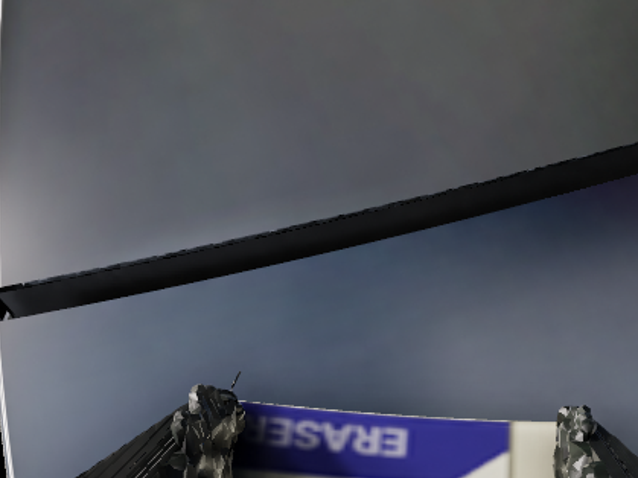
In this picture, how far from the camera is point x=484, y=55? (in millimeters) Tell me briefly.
Looks like 145 millimetres.
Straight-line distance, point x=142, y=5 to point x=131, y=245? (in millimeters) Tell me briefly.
55 millimetres or so.
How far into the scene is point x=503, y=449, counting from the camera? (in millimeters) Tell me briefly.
Around 94 millimetres.
